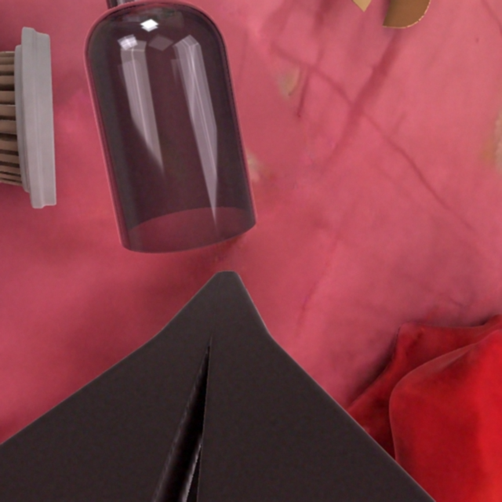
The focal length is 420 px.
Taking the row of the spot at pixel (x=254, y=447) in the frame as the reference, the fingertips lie above it.
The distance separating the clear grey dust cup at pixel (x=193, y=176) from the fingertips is 0.056m.
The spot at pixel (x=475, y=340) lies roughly 0.317m from the fingertips.
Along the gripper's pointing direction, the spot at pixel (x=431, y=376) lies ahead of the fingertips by 0.103m.
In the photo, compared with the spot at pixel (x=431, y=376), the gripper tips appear higher.
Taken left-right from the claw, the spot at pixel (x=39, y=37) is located 0.051m to the left.
